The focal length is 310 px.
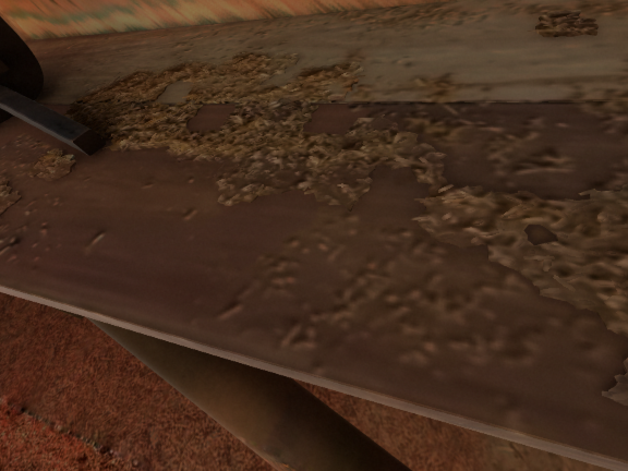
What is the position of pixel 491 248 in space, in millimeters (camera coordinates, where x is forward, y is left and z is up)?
(119, -69, -5)

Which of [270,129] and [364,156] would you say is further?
[270,129]

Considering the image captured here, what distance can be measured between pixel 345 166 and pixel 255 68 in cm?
13.6

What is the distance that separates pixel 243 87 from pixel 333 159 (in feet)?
0.361

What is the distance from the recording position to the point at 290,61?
0.231 m

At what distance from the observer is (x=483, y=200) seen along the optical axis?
131 millimetres

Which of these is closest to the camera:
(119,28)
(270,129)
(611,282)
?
(611,282)

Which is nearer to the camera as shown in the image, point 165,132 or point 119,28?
point 165,132

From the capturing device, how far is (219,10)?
0.972ft

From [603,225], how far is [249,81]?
8.83 inches

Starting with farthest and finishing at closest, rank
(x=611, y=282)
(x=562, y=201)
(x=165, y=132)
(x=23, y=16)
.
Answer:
(x=23, y=16), (x=165, y=132), (x=562, y=201), (x=611, y=282)

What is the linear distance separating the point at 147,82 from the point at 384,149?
21.9cm

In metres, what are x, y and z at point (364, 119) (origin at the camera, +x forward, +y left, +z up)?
(0.177, -0.029, 0.067)

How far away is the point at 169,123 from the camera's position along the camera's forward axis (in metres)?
0.220

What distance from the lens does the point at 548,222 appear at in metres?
0.120

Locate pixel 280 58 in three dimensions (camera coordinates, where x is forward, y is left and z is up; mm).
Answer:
(240, 25, 137)

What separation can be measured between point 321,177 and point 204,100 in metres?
0.129

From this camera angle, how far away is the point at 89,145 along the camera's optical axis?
0.706ft

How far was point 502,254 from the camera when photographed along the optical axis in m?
0.117

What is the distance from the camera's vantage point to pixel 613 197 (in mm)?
120

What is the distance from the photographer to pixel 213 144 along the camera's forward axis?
0.643 ft

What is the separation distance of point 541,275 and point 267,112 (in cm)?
17.3
